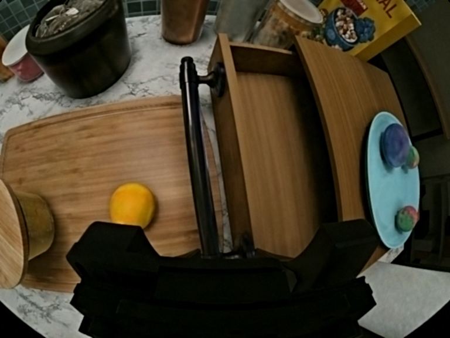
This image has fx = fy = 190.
tip-to-dark round pot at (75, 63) offset (inches) = left by 8, then up by 7, then forward by 5
the yellow fruit at (132, 197) distance from viewpoint (inches) = 8
planar gripper move to the yellow fruit at (132, 197) (inches) = left by 4, then up by 0
point (119, 167) distance from fingertips (inches) = 8
